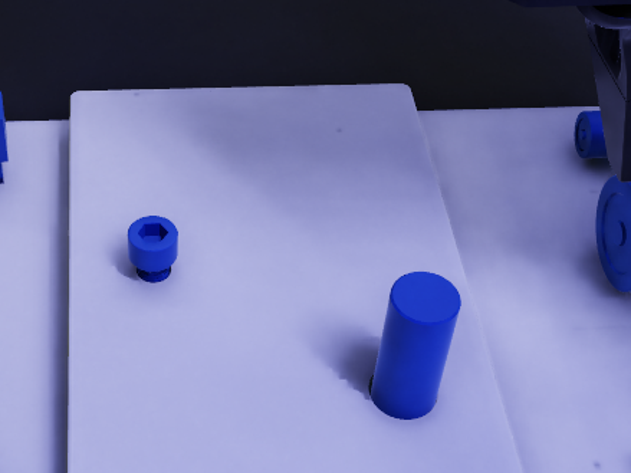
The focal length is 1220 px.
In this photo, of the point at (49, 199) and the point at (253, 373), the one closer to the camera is the point at (253, 373).
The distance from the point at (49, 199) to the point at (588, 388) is 0.161 m.
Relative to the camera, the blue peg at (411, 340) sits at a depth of 0.274 m.
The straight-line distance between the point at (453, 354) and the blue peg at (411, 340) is 0.039 m.
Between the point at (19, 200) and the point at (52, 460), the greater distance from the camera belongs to the point at (19, 200).
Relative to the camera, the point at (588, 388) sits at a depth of 0.324 m.
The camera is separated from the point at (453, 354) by 0.309 m.
